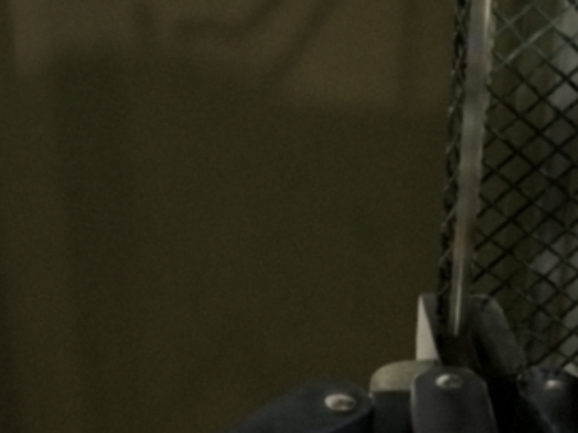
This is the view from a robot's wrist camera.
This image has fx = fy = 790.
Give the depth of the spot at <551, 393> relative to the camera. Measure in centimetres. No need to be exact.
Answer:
12 cm
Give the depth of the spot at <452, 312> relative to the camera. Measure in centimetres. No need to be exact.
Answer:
14 cm
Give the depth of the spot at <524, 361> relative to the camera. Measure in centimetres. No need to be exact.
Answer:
14 cm
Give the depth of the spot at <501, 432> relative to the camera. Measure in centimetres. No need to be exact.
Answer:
13 cm
